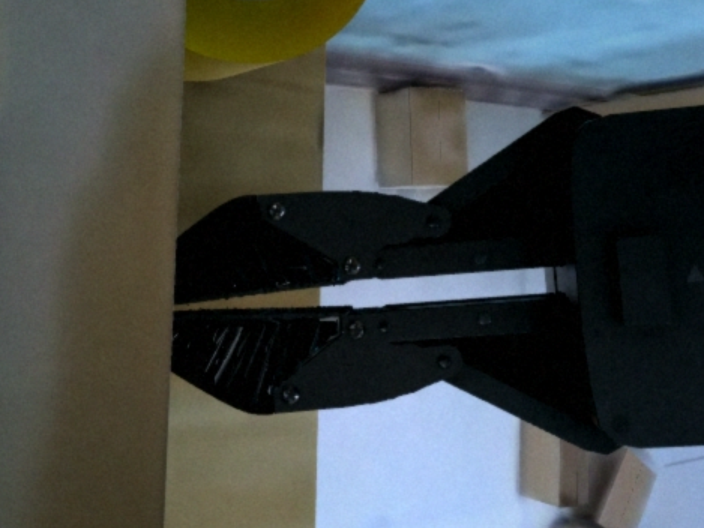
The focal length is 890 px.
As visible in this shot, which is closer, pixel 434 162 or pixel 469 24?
pixel 469 24

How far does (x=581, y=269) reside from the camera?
21.7 centimetres

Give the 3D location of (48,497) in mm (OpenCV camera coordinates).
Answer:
(-66, 50, 191)

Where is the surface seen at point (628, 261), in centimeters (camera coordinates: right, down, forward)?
(6.4, -0.1, 21.4)

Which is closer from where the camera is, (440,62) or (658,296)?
(658,296)

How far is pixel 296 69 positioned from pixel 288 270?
159 millimetres

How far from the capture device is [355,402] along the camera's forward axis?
23.5cm

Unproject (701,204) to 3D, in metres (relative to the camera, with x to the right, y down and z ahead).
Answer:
(0.081, -0.014, 0.215)

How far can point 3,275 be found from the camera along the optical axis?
0.604 ft

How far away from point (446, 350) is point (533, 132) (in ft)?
0.199

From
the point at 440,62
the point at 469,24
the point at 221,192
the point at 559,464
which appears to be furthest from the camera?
the point at 559,464

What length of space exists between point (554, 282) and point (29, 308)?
14.1 centimetres

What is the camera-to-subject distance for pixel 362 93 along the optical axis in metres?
1.365

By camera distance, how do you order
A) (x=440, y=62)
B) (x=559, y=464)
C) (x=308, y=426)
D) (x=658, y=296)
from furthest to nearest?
1. (x=559, y=464)
2. (x=440, y=62)
3. (x=308, y=426)
4. (x=658, y=296)

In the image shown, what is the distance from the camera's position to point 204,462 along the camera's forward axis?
1.158ft

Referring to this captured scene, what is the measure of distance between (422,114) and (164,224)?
1.152 meters

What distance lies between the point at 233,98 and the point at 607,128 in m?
0.181

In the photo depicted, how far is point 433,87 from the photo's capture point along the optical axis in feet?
4.487

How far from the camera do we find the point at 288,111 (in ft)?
1.226

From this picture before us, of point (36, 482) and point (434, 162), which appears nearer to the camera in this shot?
point (36, 482)

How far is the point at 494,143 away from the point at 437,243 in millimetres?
1333

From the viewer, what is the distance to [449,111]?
136.3 cm

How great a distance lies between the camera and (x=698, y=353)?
0.708ft
